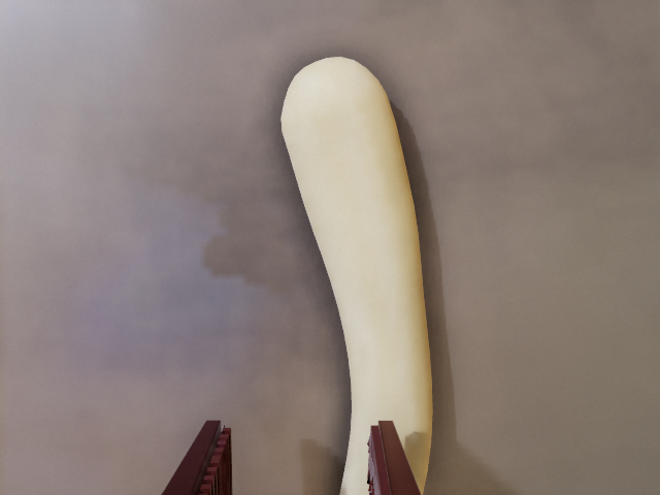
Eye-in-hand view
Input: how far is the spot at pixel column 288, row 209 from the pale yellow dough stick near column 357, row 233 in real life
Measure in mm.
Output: 31 mm.
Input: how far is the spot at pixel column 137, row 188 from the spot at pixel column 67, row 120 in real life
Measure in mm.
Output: 27 mm.
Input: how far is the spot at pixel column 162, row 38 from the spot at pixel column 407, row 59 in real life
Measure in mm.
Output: 72 mm.
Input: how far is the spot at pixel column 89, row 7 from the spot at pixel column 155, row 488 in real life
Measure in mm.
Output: 150 mm.
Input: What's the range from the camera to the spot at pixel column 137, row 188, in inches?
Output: 8.1 in.
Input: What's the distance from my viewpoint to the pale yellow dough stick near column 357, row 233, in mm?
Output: 190 mm.
